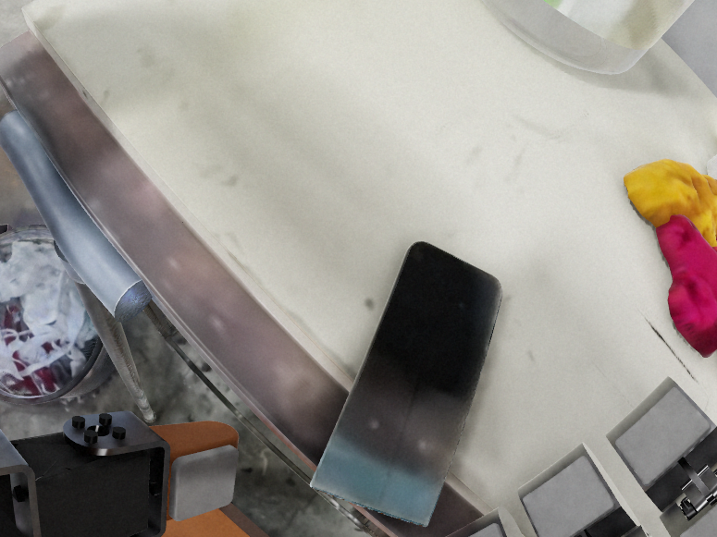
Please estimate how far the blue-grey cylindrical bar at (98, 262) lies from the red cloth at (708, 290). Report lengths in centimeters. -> ~29.9 cm
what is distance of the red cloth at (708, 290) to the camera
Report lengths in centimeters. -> Approximately 19.5 cm.
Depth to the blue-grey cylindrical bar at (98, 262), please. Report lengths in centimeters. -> The depth is 16.5 cm.
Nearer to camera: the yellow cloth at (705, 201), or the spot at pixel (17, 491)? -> The spot at pixel (17, 491) sits closer.
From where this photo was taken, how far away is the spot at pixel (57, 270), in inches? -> The depth is 27.8 in.
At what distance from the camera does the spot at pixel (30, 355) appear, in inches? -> Roughly 26.0 in from the viewpoint.
